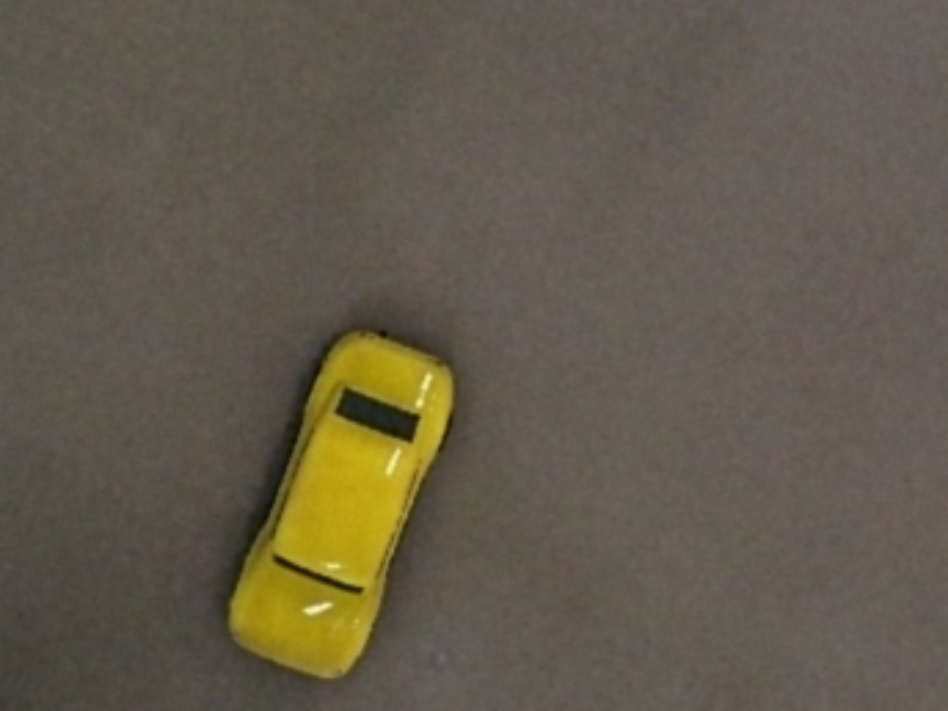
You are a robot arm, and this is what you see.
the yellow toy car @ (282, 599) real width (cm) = 4.5
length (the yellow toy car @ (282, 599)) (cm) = 10.6
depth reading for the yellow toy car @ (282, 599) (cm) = 23.7
